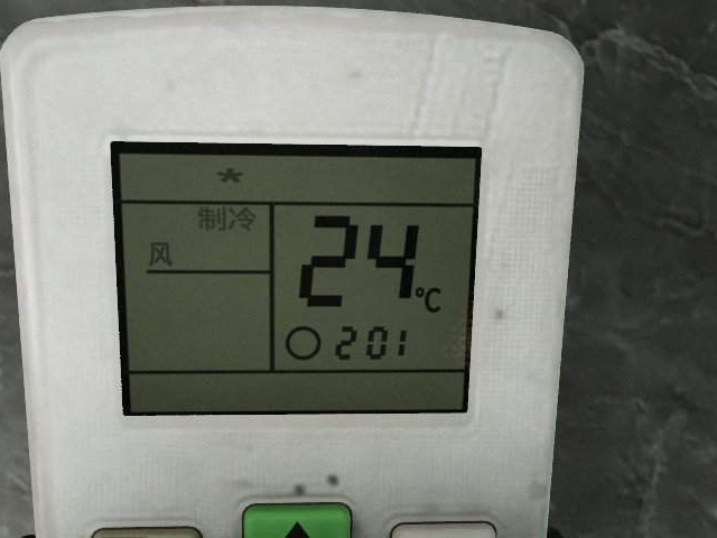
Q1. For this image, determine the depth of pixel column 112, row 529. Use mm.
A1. 81 millimetres

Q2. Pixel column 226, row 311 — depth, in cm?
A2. 7.7 centimetres

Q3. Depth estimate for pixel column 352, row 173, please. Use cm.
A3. 7.5 centimetres

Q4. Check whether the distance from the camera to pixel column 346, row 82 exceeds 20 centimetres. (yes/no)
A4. no

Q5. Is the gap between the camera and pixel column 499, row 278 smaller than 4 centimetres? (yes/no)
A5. no

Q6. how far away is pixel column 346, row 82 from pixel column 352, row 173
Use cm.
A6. 0.8 centimetres

